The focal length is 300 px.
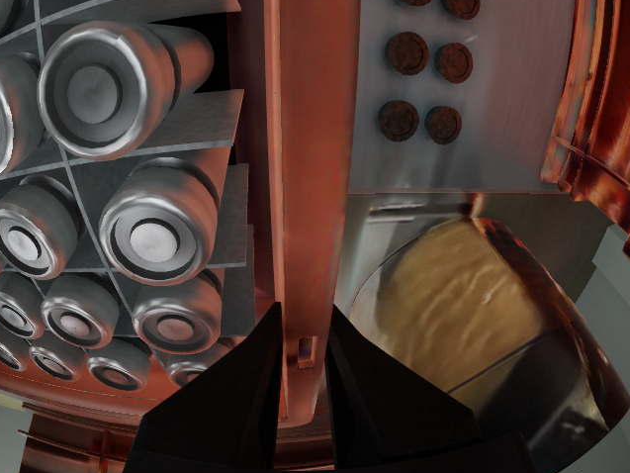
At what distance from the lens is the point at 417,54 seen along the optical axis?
0.130m

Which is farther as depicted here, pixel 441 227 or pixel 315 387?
pixel 441 227

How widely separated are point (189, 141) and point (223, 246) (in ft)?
0.134

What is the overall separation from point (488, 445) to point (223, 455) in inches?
1.70

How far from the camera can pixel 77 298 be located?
83mm

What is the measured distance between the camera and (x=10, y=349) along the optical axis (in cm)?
9.5

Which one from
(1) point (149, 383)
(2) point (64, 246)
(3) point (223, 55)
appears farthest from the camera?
(1) point (149, 383)

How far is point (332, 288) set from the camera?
82 mm

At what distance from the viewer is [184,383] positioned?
0.399 feet

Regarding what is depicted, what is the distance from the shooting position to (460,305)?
0.538ft

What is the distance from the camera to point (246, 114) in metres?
0.138

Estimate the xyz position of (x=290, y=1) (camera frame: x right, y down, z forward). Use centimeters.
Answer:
(-0.3, -3.9, 3.9)

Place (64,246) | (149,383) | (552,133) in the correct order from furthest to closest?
(552,133) > (149,383) > (64,246)

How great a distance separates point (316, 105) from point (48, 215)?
0.267 feet

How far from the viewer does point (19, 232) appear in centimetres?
5.9

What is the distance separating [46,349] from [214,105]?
5.53 inches

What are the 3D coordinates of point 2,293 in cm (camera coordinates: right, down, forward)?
(-12.4, 2.5, 7.2)

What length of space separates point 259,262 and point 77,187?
0.456ft

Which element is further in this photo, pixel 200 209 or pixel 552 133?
pixel 552 133

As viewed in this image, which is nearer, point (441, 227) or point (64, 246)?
point (64, 246)

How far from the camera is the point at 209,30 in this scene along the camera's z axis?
0.108m

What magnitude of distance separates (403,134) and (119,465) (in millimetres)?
299

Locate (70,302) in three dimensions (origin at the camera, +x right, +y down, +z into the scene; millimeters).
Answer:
(-86, 25, 80)
